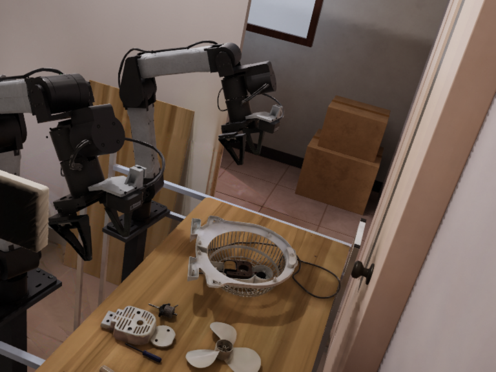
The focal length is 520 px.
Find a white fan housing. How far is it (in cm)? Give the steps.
Pixel: (203, 265)
Edges: (195, 249), (294, 269)
Apparent span = √((294 - 195)² + (269 - 249)²) = 101 px
Real span ≈ 24.6 cm
Distance from the camera = focal length · real span / apparent span = 520 · 24.6 / 101 = 126.7 cm
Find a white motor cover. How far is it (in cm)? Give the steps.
Pixel: (154, 331)
Edges: (104, 316), (174, 338)
Apparent span = √((174 - 104)² + (338 - 316)²) = 73 px
Real span ≈ 15.5 cm
Distance from the camera = focal length · real span / apparent span = 520 · 15.5 / 73 = 110.4 cm
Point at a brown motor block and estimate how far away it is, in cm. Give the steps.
Pixel: (236, 265)
Edges: (222, 268), (252, 270)
Apparent span = √((252 - 222)² + (270 - 268)²) = 30 px
Real span ≈ 7.5 cm
Distance from the camera = focal length · real span / apparent span = 520 · 7.5 / 30 = 130.0 cm
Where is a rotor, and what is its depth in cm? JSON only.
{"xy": [164, 311], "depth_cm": 114.5}
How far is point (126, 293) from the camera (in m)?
1.201
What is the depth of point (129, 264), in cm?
152.7
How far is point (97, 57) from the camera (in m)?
2.319
